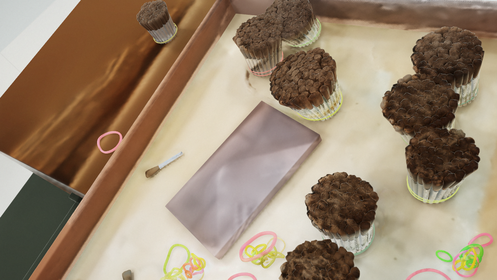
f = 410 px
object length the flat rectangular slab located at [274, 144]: 180 mm.
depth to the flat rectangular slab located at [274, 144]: 492 mm.
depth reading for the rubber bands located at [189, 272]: 450 mm.
